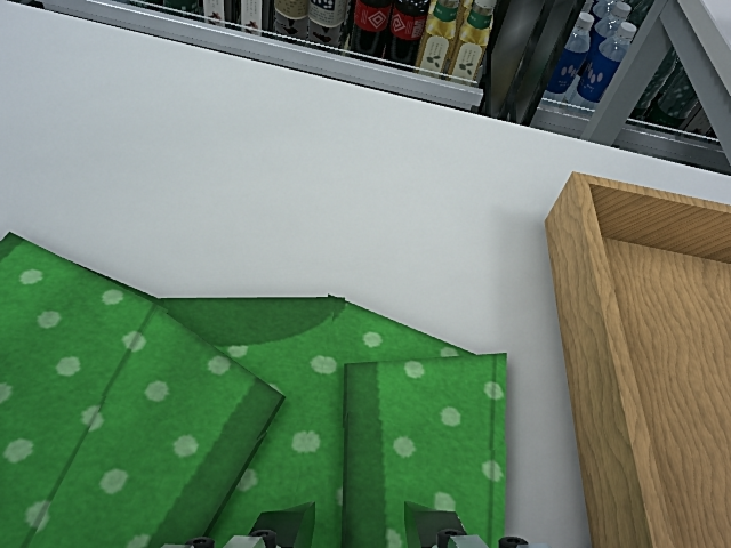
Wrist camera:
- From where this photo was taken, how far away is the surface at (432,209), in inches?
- 13.1 in
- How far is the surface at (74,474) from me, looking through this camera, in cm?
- 19.4 cm
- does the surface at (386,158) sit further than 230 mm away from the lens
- Yes
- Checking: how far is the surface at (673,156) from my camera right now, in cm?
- 110.8 cm
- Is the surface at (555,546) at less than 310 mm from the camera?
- Yes
